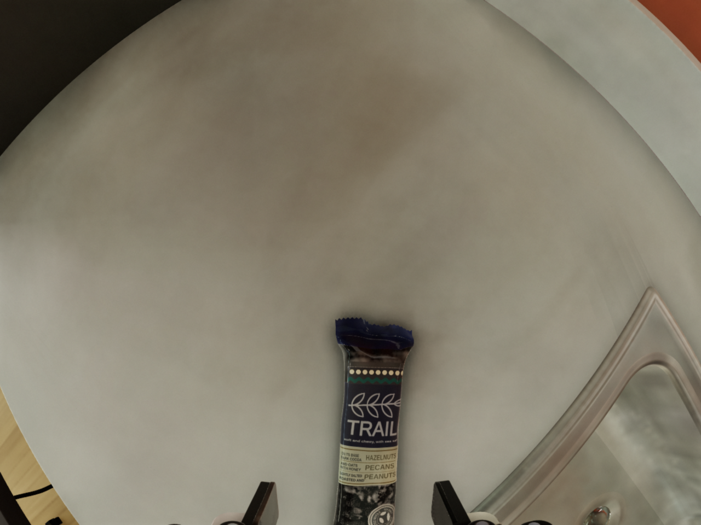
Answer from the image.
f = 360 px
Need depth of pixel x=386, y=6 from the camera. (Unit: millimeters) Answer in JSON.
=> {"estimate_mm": 283}
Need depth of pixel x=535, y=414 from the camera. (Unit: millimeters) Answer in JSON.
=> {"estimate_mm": 203}
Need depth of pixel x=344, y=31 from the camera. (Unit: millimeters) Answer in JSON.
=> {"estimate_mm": 273}
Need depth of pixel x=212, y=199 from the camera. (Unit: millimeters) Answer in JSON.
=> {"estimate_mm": 234}
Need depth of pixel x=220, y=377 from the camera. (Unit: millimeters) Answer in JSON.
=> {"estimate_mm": 207}
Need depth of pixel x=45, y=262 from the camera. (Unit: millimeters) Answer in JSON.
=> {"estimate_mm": 221}
